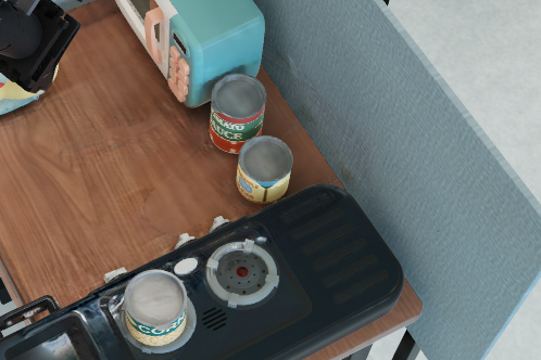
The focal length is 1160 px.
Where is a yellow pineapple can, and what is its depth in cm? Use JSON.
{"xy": [249, 189], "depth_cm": 138.9}
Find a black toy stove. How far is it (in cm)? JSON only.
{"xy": [321, 243], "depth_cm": 134.0}
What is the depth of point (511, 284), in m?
1.171
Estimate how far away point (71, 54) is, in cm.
149.6
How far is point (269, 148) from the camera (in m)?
1.392
